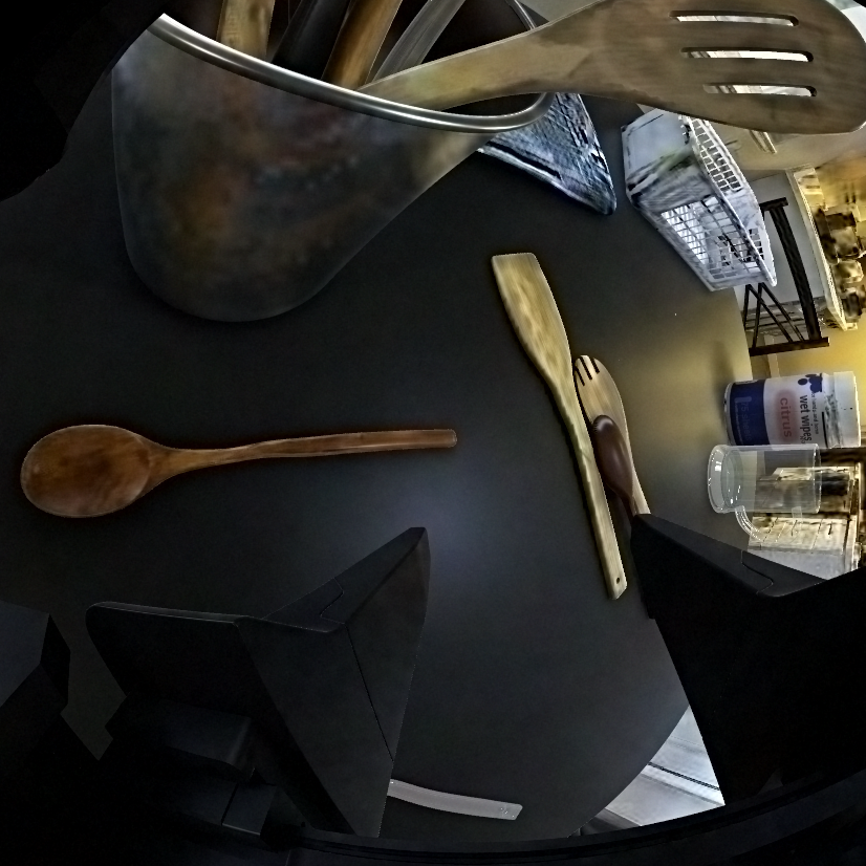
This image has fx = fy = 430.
finger alignment to the small brown wooden spoon at 69,467 (metres; count right and down as positive): -0.19, -0.01
fingertip-to-light wooden spatula at 537,317 distance (metres): 0.24
the small brown wooden spoon at 69,467 along-axis distance ahead of gripper (metres): 0.02
tool tip to the point at 455,245 (metres): 0.24
